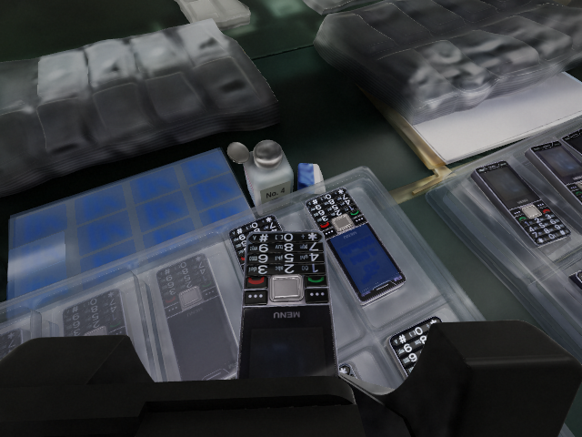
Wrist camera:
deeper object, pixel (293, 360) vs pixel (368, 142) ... pixel (368, 142)
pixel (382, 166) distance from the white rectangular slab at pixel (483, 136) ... 0.171 meters
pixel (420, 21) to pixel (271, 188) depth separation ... 0.202 meters
